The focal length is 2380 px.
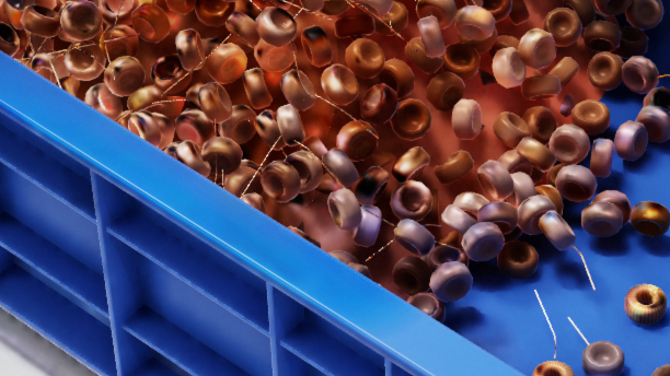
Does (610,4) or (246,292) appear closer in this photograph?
(246,292)

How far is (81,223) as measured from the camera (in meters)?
0.68

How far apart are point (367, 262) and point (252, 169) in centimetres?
4.5

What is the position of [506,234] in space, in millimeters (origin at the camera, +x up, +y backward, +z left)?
(-14, -726, -52)

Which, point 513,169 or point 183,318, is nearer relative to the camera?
point 183,318

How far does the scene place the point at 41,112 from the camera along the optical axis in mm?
644

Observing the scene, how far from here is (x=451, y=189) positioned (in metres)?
0.73

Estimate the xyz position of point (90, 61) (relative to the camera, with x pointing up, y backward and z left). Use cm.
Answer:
(3.9, -73.4, 7.6)

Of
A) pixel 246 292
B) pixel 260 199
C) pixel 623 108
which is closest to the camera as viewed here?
pixel 246 292

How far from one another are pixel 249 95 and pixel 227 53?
0.048 feet

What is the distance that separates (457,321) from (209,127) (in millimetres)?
96

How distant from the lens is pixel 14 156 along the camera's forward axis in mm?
674

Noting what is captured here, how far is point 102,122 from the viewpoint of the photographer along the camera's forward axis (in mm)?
640

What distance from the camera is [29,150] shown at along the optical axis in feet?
2.22

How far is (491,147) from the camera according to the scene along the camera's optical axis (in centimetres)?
74.4

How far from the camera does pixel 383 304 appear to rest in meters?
0.59

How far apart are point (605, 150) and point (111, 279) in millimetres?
169
